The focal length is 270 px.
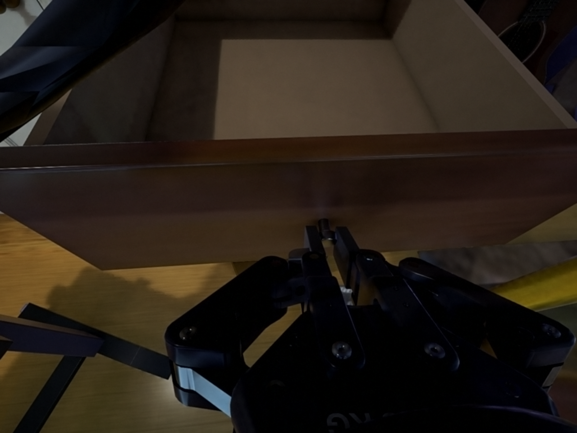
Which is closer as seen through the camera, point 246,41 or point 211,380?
point 211,380

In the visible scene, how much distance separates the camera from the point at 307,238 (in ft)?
0.51

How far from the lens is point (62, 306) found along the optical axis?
111.5cm

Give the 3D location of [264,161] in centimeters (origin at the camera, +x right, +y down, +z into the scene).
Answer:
(-1.1, -2.5, 12.2)

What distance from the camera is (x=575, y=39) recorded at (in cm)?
79.8

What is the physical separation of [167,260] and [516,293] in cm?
64.2

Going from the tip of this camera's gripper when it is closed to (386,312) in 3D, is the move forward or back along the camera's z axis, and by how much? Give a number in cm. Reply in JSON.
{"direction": "back", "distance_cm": 8.2}

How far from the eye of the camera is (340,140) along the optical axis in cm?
13.0

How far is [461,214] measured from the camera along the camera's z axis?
184 millimetres

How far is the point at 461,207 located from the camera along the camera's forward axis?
175mm

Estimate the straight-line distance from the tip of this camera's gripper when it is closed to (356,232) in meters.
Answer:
0.03

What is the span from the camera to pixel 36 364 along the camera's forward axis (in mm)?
1008

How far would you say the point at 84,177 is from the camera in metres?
0.12

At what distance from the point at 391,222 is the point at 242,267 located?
2.917 ft

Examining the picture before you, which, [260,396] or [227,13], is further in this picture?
[227,13]

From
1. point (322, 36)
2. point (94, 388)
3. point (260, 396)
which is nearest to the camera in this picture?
point (260, 396)

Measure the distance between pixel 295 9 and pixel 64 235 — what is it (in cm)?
41.8

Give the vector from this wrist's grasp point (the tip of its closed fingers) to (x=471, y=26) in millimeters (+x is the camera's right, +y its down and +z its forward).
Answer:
(142, -187, 70)

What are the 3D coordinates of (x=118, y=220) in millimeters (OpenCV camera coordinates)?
(-97, 2, 154)

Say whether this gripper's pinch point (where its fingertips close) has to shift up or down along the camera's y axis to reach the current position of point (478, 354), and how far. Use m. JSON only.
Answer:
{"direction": "down", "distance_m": 0.026}

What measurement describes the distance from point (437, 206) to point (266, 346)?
1.06m

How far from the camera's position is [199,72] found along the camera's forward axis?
1.080 ft

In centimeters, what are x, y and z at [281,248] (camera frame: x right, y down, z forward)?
(-0.6, 2.5, 20.7)

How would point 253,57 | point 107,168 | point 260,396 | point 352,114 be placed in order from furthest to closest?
point 253,57
point 352,114
point 107,168
point 260,396

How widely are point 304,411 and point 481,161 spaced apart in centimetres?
13.8

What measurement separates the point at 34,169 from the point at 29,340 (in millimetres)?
812

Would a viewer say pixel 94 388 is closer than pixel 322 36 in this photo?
No
